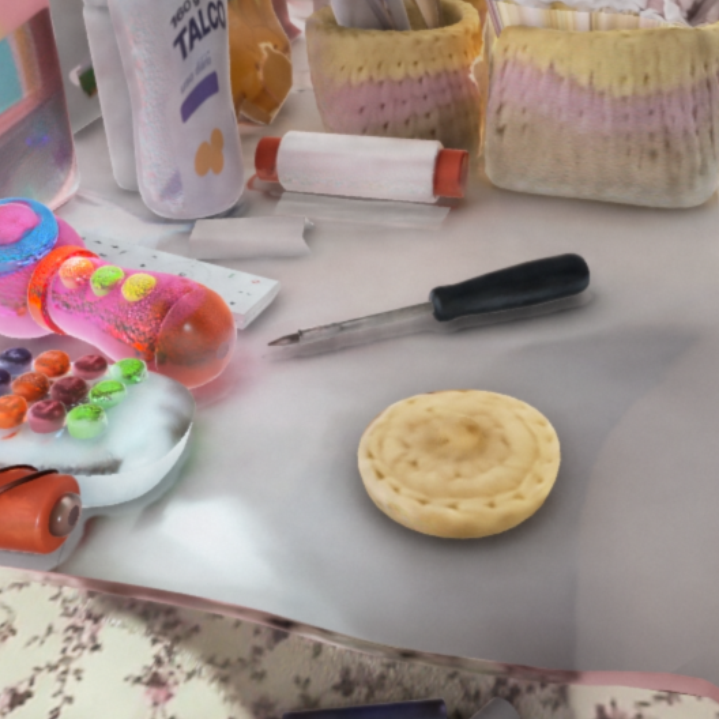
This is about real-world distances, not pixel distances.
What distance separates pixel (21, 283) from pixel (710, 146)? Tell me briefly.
Going straight from pixel (21, 283) to pixel (710, 146) covers 38 cm.

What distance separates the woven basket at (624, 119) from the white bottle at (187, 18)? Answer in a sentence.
Going straight from the woven basket at (624, 119) to the white bottle at (187, 18) covers 25 cm.

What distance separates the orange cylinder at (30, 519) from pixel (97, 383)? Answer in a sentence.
Going straight from the orange cylinder at (30, 519) to pixel (97, 383) covers 7 cm.

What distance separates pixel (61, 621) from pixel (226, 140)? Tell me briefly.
Going straight from pixel (61, 621) to pixel (226, 140) covers 33 cm.

